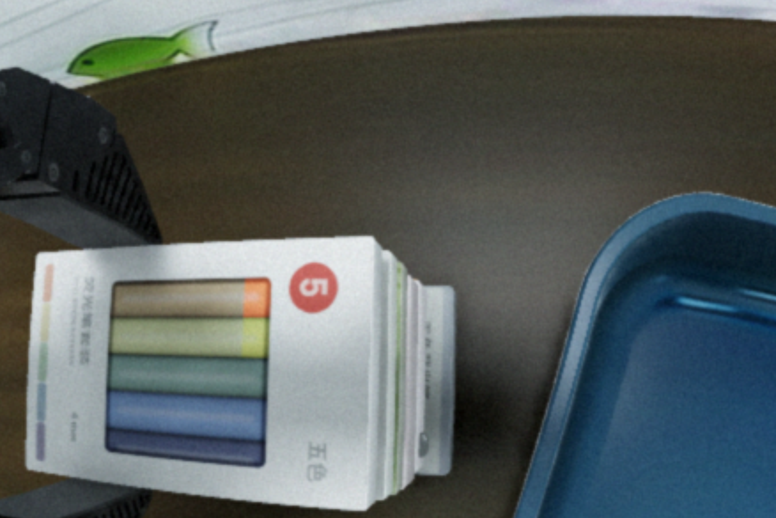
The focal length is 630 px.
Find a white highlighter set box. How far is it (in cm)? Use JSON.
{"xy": [142, 352], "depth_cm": 18.5}
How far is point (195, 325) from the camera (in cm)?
18.1
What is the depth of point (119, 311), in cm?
18.9
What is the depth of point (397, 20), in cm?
29.8
